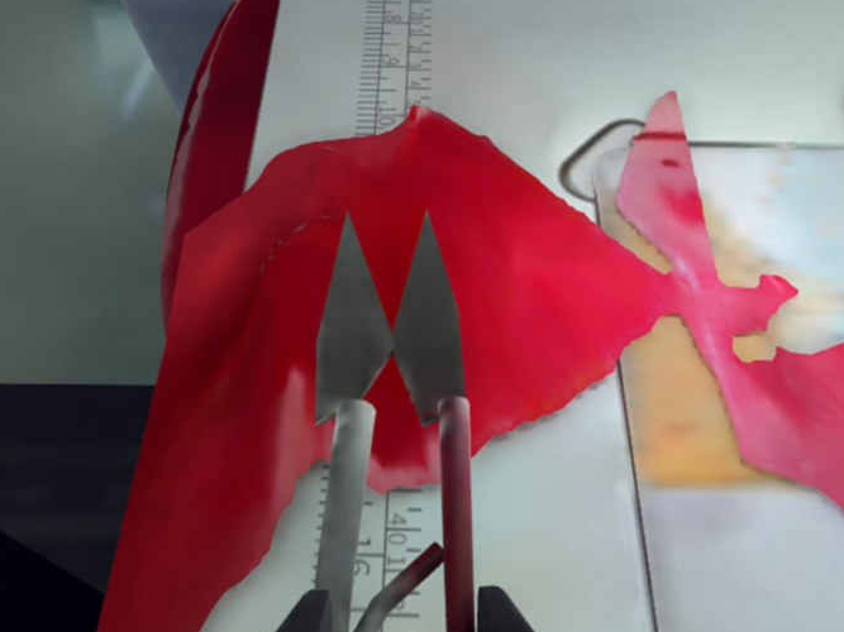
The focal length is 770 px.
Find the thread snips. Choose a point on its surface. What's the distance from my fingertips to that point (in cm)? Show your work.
Where the fingertips would meet: pixel (405, 624), depth ≈ 10.3 cm
Thread snips: pixel (434, 322), depth ≈ 13.2 cm
Ahead = object depth - fingertip depth = 13.2 - 10.3 = 2.9 cm
Right of the fingertips ≈ 0.4 cm
Down from the fingertips ≈ -3.8 cm
Distance = √(ahead² + right² + down²) = √(2.9² + 0.4² + (-3.8)²) = 4.8 cm
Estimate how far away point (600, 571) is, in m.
0.188
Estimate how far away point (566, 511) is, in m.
0.197
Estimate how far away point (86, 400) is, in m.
0.806
